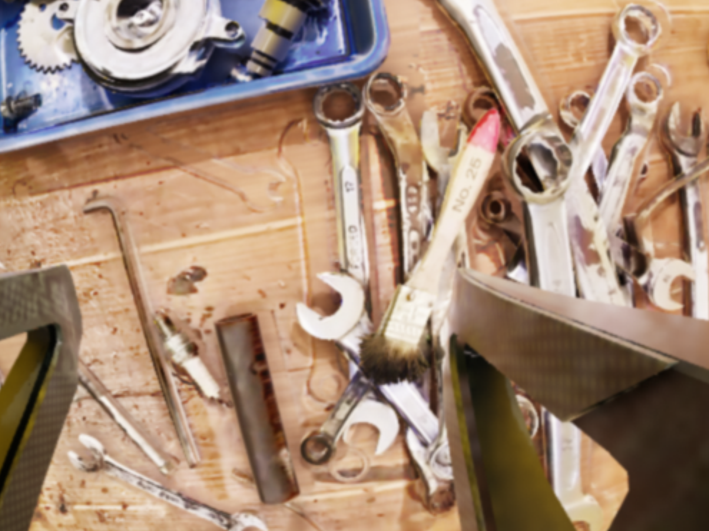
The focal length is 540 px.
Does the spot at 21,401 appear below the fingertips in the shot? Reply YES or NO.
YES

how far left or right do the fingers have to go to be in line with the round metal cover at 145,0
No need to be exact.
Left by 4 inches

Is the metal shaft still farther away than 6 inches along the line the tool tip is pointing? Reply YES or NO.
YES

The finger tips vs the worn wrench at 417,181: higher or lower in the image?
Lower

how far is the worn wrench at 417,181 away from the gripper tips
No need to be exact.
~8 inches

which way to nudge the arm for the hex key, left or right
Left

